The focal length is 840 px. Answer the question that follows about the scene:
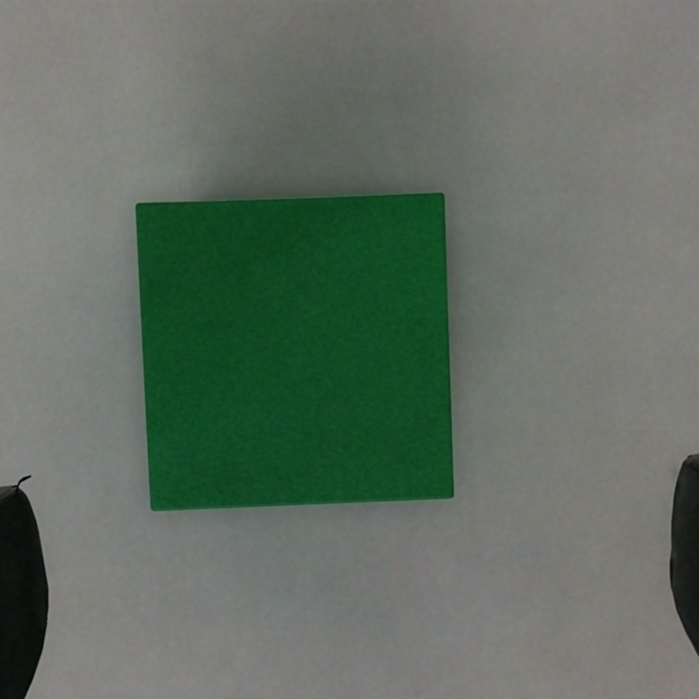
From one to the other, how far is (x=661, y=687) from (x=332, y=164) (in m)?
0.140

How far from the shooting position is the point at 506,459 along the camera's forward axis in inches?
7.42

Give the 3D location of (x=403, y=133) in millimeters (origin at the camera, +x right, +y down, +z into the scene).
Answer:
(12, -47, 184)

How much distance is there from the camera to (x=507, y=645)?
0.191m

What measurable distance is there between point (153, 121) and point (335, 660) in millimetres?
126

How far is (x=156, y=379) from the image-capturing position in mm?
136

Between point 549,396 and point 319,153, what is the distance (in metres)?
0.074

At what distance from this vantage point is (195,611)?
18.8 centimetres

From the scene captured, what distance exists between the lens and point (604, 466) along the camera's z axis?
0.189 m

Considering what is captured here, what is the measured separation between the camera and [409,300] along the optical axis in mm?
136

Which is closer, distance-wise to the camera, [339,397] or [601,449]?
[339,397]

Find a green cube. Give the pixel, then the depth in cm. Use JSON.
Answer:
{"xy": [315, 329], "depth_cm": 13.6}

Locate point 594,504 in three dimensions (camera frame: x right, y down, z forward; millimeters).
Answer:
(55, 35, 190)

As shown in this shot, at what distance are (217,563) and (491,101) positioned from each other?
119 mm

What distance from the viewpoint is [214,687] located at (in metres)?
0.189

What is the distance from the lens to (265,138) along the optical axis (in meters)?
0.183

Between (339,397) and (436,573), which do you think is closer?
(339,397)
